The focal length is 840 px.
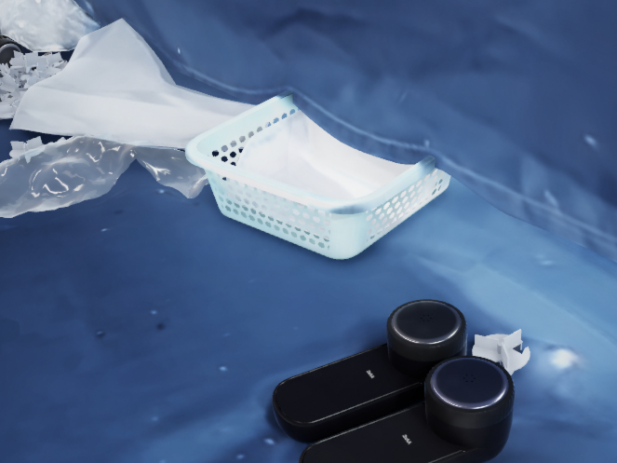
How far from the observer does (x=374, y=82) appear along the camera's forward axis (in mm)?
834

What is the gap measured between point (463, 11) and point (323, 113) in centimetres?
20.4

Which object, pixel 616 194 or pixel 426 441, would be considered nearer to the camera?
pixel 426 441

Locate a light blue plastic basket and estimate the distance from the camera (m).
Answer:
(355, 222), 0.736 m

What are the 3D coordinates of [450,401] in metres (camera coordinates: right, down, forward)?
(0.089, 0.105, 0.523)

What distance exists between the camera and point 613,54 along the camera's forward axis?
0.616 meters

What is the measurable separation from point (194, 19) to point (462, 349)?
66.3cm

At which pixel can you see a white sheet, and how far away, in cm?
(106, 60), 114.3 cm

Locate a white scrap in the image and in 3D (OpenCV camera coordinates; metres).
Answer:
[4,82], at (-0.421, -0.206, 1.169)

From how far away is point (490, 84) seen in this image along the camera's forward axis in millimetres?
721

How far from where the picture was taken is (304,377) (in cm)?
60.0

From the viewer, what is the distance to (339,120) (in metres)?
0.872

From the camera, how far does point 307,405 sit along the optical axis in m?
0.576

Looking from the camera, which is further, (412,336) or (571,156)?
(571,156)

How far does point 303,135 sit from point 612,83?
0.391 meters

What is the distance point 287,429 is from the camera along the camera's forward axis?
57.0 cm

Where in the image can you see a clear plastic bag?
(32, 180)

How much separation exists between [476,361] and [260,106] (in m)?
0.447

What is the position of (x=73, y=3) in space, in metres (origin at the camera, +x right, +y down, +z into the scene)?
(-0.356, -0.346, 1.284)

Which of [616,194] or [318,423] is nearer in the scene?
[318,423]

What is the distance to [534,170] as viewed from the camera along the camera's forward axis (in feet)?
2.309
